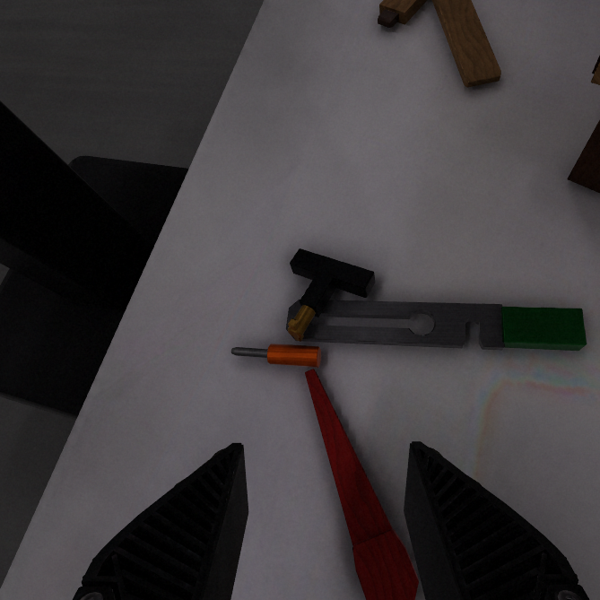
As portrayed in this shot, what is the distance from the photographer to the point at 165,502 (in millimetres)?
102

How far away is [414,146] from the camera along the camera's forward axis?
0.258 meters

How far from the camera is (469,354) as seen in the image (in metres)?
0.203

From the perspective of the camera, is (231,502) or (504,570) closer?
(504,570)

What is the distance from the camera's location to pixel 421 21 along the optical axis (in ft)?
0.980

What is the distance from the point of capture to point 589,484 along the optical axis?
0.565 ft

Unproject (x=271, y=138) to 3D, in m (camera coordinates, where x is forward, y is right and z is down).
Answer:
(0.286, -0.018, -0.108)

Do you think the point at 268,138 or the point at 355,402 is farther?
the point at 268,138

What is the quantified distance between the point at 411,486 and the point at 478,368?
101 mm

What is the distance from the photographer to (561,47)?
0.263 m

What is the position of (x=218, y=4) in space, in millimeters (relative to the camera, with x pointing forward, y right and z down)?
(1624, -301, -1112)

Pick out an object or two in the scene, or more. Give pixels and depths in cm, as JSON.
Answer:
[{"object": "wedge", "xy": [367, 517], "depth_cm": 17.9}, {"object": "long flat bar", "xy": [505, 322], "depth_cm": 19.5}]

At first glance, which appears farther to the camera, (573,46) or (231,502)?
(573,46)

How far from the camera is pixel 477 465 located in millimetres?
184

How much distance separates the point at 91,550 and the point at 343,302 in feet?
0.559

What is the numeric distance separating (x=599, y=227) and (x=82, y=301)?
2.910 ft

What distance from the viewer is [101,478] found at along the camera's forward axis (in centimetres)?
22.1

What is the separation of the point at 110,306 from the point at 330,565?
759mm
